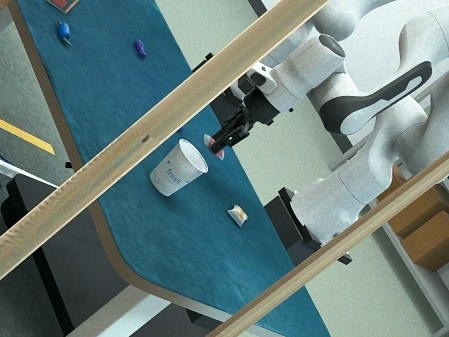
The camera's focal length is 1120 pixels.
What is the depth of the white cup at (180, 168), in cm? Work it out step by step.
True size ≈ 11.4 cm
Opposite edges: (158, 190), (198, 151)
Size in pixels = √((198 − 158)² + (190 − 151)²) = 56 px
Distance = focal length × true size / size in pixels = 1120 × 11.4 / 56 = 228.0 cm
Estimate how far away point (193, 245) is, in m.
2.11
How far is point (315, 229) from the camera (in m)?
2.71
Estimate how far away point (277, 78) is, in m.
2.31
